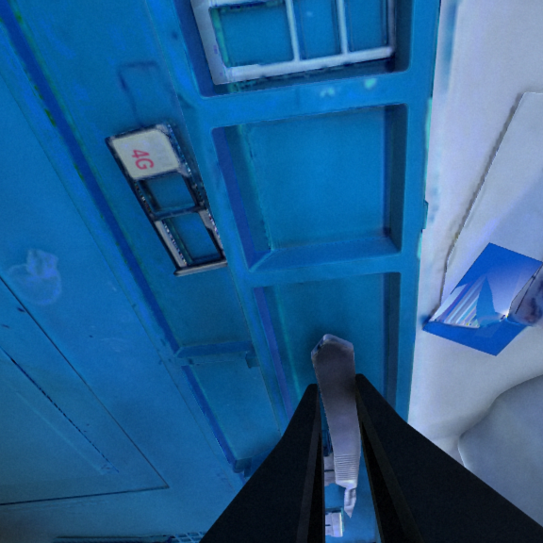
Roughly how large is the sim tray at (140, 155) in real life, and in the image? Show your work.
True size ≈ 3.8 cm
Edge pixels: (135, 129), (200, 272)
Size in pixels = √((200 − 135)² + (272 − 129)²) = 157 px
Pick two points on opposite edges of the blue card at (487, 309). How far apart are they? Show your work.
True size ≈ 3.8 cm
Edge pixels: (461, 343), (528, 257)
Size in pixels = √((528 − 461)² + (343 − 257)²) = 109 px
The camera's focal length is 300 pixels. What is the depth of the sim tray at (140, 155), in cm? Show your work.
Distance = focal length × true size / size in pixels = 300 × 3.8 / 157 = 7.3 cm
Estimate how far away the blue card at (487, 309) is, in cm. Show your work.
Distance = focal length × true size / size in pixels = 300 × 3.8 / 109 = 10.5 cm
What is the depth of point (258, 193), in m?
0.08
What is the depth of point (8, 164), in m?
0.07
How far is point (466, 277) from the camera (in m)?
0.10
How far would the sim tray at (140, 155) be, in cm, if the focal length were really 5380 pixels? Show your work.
Distance = focal length × true size / size in pixels = 5380 × 3.8 / 157 = 130.2 cm
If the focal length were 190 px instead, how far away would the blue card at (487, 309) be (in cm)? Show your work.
Distance = focal length × true size / size in pixels = 190 × 3.8 / 109 = 6.6 cm
